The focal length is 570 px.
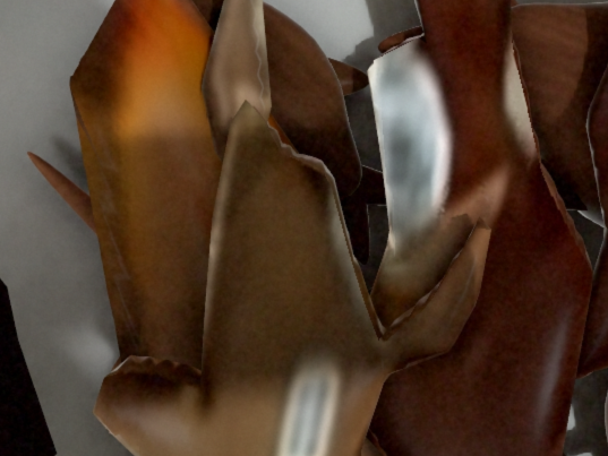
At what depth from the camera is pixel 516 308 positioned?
0.113m

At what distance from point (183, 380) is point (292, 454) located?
0.026 meters

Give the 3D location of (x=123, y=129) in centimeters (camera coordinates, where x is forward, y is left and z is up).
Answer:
(12.0, 3.7, 2.0)

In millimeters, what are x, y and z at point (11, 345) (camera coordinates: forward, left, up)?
(66, 33, -13)

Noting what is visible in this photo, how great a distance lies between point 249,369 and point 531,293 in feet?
0.192

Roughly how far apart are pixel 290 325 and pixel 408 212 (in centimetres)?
3.6

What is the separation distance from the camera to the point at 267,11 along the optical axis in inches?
5.22

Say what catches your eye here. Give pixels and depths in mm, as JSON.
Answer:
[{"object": "carved hammerhead", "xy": [311, 370], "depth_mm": 112}]

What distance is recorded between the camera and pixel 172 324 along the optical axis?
125 mm

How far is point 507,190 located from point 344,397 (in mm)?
54

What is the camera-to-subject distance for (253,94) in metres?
0.120

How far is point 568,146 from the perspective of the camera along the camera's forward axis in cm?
12.8

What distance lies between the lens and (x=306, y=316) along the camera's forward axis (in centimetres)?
11.3

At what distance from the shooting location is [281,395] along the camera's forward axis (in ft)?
0.369

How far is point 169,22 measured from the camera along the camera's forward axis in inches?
4.88
